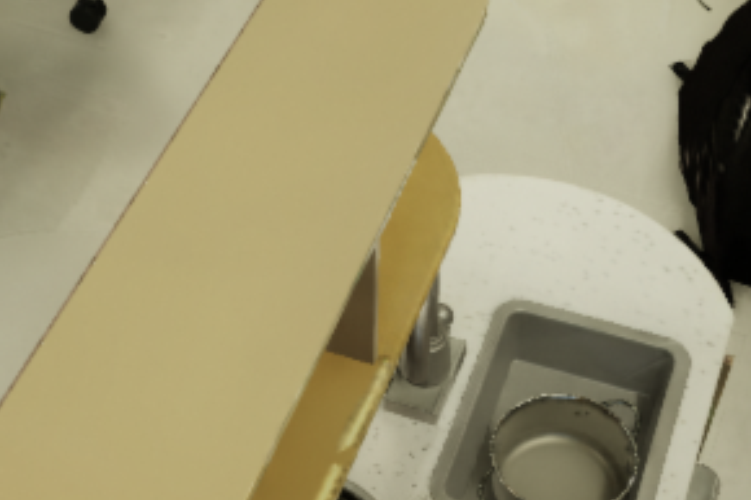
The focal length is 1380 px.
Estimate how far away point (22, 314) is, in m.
2.110
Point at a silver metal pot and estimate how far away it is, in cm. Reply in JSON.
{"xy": [583, 459], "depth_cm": 129.2}
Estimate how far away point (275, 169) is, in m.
0.876
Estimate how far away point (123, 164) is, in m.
2.300
